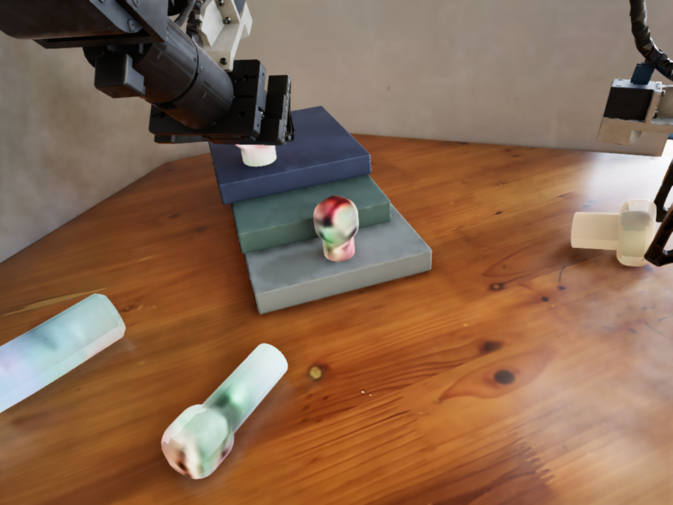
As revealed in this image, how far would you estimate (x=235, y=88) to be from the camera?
38.6 centimetres

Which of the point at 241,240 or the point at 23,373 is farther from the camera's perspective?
the point at 241,240

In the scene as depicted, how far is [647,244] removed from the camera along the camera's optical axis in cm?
41.0

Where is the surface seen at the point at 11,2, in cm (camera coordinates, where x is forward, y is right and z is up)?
(22.0, -15.6, 12.0)

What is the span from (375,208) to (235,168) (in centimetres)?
16.2

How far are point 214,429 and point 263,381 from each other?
0.165 ft

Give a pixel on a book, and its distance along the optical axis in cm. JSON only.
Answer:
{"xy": [278, 267], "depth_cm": 43.1}

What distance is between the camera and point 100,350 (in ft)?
1.260

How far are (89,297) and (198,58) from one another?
214 mm

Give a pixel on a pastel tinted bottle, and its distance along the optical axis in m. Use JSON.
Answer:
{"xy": [79, 339], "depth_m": 0.364}

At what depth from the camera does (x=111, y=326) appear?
0.379 meters

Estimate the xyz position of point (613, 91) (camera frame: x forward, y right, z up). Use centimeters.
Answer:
(36.3, 21.9, 12.7)

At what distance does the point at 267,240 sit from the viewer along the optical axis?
45.2 cm

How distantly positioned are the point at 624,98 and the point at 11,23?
413mm

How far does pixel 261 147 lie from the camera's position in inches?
19.20

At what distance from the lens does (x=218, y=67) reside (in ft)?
1.210

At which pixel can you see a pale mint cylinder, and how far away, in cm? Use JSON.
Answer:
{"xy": [198, 437], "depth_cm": 27.7}

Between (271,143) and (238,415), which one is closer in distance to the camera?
(238,415)

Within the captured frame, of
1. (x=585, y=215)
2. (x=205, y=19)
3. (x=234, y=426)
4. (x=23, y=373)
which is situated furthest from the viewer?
(x=585, y=215)

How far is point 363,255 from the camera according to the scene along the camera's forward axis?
0.437 meters
